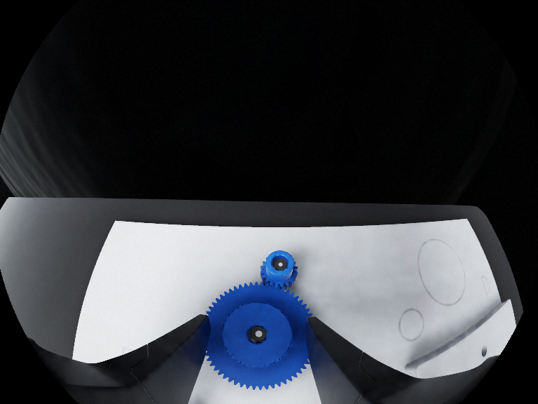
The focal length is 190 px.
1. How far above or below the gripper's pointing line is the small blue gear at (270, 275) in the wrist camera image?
Up 0.016 m.
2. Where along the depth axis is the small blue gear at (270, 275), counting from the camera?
~0.100 m.
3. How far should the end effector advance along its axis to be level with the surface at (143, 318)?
~0.011 m.
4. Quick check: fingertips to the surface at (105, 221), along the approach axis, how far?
~0.074 m.
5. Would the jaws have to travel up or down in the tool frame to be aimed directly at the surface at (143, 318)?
Down.
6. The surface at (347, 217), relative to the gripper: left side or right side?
Right.
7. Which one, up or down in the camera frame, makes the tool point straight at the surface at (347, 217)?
Up.
